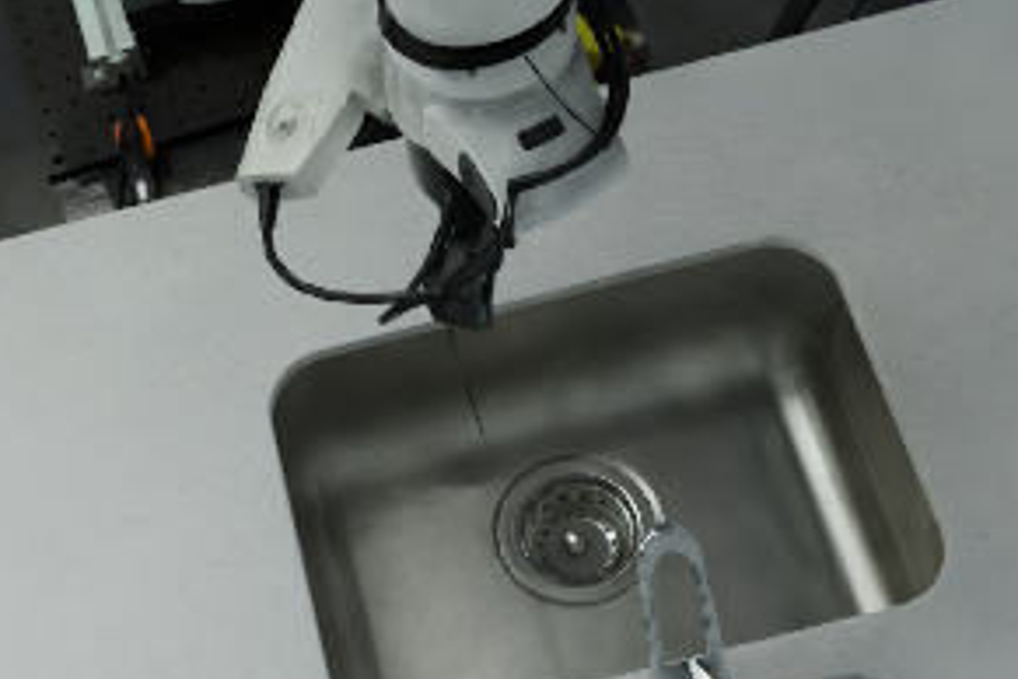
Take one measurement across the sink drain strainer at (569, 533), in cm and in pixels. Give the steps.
Physical size ~ 8.1 cm
Edges: (521, 533), (632, 533)
Size in pixels = 632 - 521 = 111 px
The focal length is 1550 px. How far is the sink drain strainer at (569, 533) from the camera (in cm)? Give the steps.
Depth = focal length * physical size / size in pixels = 1550 * 8.1 / 111 = 113.1 cm
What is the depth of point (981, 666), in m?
0.89
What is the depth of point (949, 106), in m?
1.04
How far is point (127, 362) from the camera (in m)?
1.03
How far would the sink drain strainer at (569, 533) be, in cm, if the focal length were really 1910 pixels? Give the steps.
Depth = focal length * physical size / size in pixels = 1910 * 8.1 / 111 = 139.4 cm
